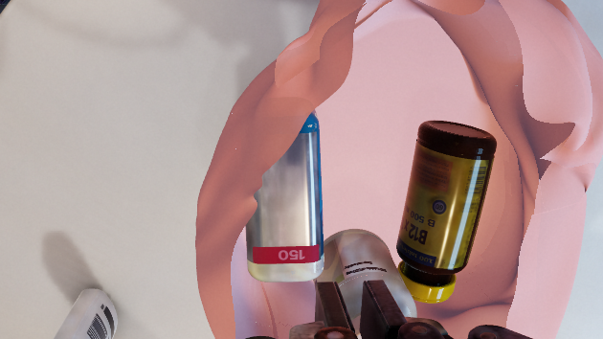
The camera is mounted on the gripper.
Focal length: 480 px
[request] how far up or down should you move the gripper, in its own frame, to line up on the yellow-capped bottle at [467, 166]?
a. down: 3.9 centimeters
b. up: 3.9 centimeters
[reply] b. up: 3.9 centimeters
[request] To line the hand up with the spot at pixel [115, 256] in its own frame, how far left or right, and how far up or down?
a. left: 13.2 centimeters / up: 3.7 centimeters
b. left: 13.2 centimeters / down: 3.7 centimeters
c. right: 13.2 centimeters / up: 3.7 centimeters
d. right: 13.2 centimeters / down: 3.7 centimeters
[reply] b. left: 13.2 centimeters / down: 3.7 centimeters
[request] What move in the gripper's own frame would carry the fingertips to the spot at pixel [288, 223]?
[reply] Left: 1.7 centimeters / up: 0.9 centimeters / forward: 8.0 centimeters.
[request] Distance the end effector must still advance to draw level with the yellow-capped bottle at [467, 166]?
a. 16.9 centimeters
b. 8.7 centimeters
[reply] b. 8.7 centimeters
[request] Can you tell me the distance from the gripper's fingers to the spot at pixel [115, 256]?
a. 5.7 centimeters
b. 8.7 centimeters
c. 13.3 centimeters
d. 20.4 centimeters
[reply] d. 20.4 centimeters
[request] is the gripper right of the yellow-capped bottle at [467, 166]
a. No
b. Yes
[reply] a. No
